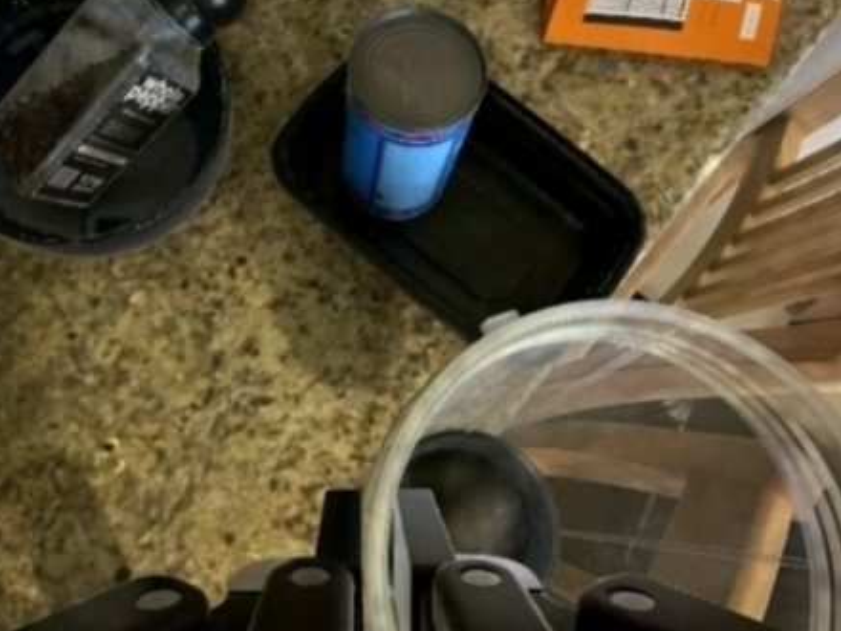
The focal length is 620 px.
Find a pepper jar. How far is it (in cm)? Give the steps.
Pixel: (98, 96)
Endpoints: (10, 183), (169, 15)
Apparent size = √((169 − 10)² + (183 − 15)²) = 231 px
Real size ≈ 13.2 cm
Depth = focal length × real size / apparent size = 620 × 13.2 / 231 = 35.4 cm
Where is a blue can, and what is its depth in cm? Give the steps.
Pixel: (388, 171)
Endpoints: (407, 219), (421, 7)
Apparent size = √((421 − 407)² + (219 − 7)²) = 212 px
Real size ≈ 12.7 cm
Depth = focal length × real size / apparent size = 620 × 12.7 / 212 = 37.1 cm
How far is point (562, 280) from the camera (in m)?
0.419
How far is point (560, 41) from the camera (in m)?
0.457
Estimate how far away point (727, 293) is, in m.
0.619
